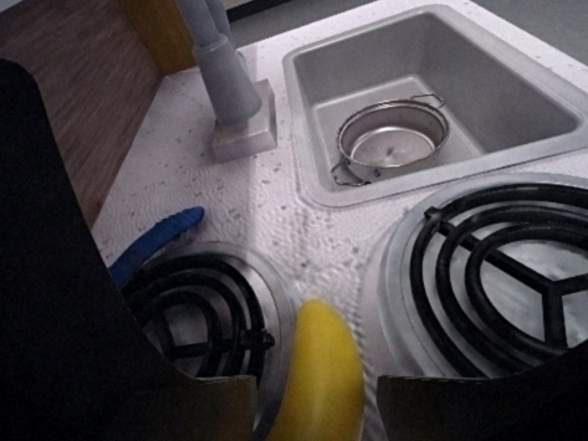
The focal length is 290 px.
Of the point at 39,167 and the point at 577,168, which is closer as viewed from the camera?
the point at 39,167

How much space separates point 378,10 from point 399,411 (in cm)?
42.0

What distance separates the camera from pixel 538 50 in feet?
0.736

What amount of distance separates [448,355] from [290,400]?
0.058 metres

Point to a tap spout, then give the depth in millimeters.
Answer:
(197, 16), 195 millimeters

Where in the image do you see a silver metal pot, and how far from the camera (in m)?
(377, 150), 0.299 m

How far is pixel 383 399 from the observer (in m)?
0.102

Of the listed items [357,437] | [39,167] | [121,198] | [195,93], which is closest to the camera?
[39,167]

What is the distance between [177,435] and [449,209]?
138 mm

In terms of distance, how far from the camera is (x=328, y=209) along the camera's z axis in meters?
0.183

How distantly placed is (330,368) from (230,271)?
2.83 inches

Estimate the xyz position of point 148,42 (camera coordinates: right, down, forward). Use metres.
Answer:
(-0.192, -0.235, 0.383)

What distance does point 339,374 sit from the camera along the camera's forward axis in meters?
0.100

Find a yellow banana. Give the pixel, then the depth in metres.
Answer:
(331, 362), 0.102 metres

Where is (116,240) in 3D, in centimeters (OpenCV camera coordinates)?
(-13.5, 1.5, 22.1)

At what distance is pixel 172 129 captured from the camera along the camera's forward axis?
1.012ft

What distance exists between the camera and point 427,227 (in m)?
0.136

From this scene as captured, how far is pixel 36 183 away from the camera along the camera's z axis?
0.065 feet

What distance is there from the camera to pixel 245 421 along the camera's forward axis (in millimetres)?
86

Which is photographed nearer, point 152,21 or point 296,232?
point 296,232
